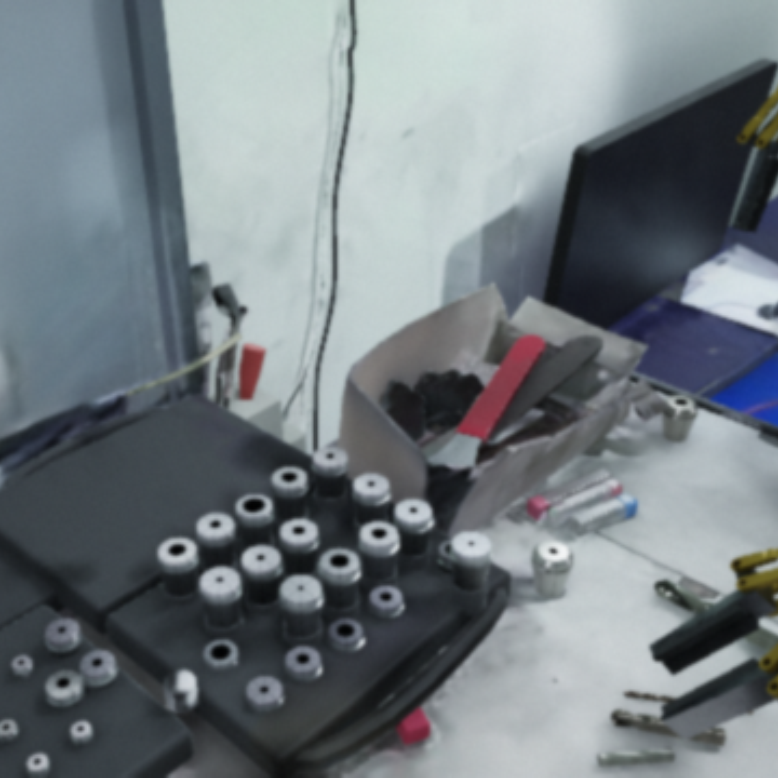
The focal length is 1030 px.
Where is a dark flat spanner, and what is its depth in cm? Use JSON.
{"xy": [539, 387], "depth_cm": 97.5}
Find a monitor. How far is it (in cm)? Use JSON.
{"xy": [612, 236], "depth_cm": 161.9}
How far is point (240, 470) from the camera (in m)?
0.907
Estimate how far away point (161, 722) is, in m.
0.681
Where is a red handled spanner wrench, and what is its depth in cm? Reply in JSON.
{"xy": [513, 377], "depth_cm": 98.2}
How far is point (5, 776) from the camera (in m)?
0.650
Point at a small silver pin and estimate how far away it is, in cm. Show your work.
Position in the image: (658, 757)
Endpoints: (596, 760), (676, 755)
Apparent span = √((676 − 596)² + (760 − 755)²) = 80 px
Real span ≈ 5.2 cm
Distance from the camera = focal length × real span ÷ apparent span = 1030 × 5.2 ÷ 80 = 67.0 cm
